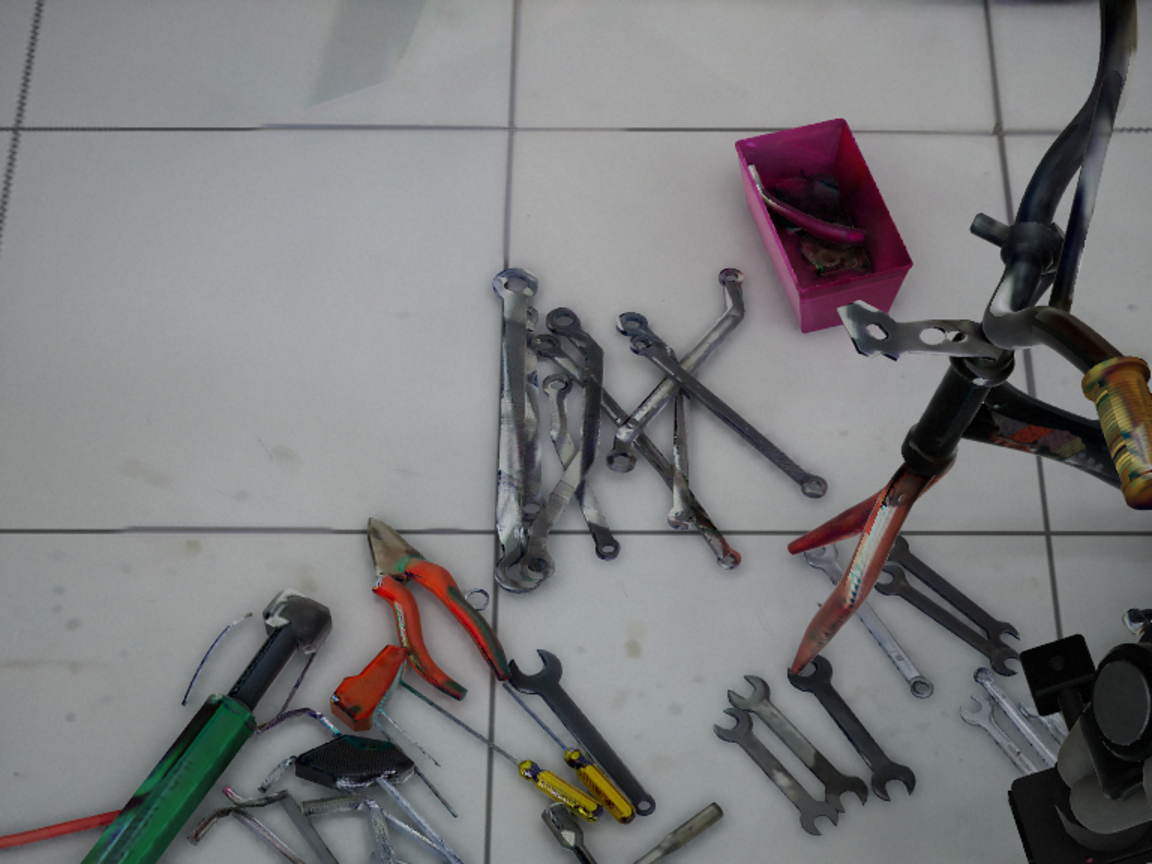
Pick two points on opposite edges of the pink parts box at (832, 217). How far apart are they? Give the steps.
Physical span ≈ 10.4 cm
Endpoints: (765, 247), (881, 196)
Span in the image = √((881 - 765)² + (247 - 196)²) = 127 px
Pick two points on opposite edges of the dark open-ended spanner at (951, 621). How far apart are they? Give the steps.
Physical span ≈ 10.3 cm
Endpoints: (892, 582), (1006, 659)
Span in the image = √((1006 - 892)² + (659 - 582)²) = 138 px
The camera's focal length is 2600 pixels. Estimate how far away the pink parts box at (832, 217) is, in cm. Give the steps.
Distance from the camera = focal length · physical span / span in the image = 2600 · 10.4 / 127 = 212.9 cm
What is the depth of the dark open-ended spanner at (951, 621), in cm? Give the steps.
Distance from the camera = focal length · physical span / span in the image = 2600 · 10.3 / 138 = 194.1 cm
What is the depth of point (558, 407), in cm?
204.2
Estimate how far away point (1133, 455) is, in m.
1.384
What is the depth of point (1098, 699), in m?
1.427
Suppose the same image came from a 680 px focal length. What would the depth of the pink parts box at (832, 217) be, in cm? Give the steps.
Distance from the camera = focal length · physical span / span in the image = 680 · 10.4 / 127 = 55.7 cm
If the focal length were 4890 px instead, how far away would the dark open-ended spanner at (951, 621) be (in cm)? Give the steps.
Distance from the camera = focal length · physical span / span in the image = 4890 · 10.3 / 138 = 365.0 cm
